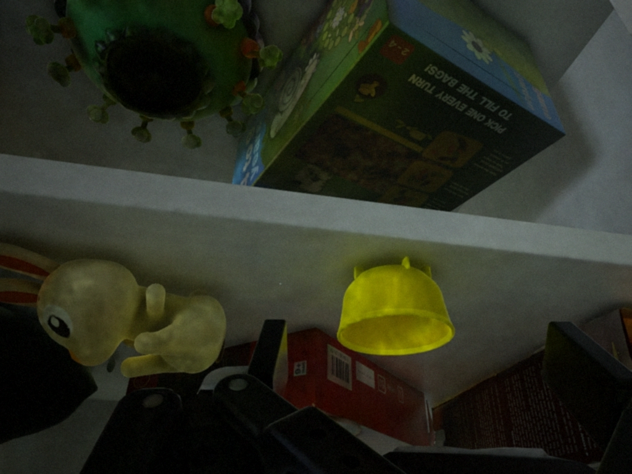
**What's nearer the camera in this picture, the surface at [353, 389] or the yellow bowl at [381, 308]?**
yellow bowl at [381, 308]

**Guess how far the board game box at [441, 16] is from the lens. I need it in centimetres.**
35.4

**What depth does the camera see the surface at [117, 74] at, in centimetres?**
41.6

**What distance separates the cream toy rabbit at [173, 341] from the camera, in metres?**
0.228

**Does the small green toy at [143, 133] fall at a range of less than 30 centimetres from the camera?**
No

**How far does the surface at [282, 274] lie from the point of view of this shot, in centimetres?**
25.6

